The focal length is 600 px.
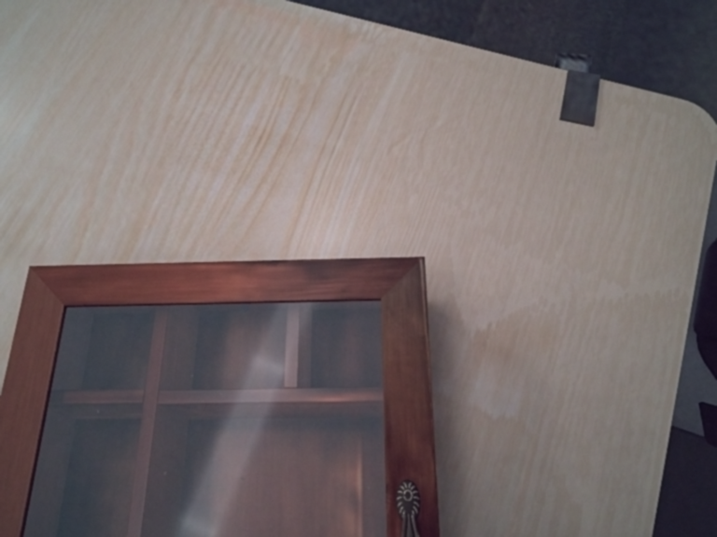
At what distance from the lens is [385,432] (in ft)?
0.832

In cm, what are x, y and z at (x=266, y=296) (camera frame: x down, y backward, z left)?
(1.3, -28.0, 4.3)

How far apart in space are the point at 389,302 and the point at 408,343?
0.070 feet

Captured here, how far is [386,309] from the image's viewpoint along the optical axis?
0.275 meters

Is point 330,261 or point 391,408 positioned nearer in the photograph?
point 391,408

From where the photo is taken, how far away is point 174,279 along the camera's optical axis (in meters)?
0.285

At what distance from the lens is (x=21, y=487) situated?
251mm

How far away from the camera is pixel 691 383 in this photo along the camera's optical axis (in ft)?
2.266

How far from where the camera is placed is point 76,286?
0.937 feet

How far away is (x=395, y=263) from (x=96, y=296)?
0.469 ft

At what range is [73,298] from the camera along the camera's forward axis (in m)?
0.283

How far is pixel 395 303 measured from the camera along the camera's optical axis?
276 mm

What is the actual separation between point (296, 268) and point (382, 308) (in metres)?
0.045

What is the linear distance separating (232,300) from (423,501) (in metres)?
0.123

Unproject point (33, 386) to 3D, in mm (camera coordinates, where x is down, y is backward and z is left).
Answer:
(53, -268, 146)

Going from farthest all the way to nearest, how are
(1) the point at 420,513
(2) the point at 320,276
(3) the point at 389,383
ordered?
(2) the point at 320,276 → (3) the point at 389,383 → (1) the point at 420,513

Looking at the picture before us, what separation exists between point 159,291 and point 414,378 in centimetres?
12.7

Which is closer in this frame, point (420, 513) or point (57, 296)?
point (420, 513)

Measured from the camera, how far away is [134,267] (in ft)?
0.946

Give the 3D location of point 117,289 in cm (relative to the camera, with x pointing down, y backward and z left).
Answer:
(1.0, -28.4, 11.5)

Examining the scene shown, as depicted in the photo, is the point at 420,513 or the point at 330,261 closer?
the point at 420,513

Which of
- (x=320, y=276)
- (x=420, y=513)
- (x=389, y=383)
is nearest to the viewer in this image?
(x=420, y=513)

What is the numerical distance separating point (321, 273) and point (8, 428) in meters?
0.153
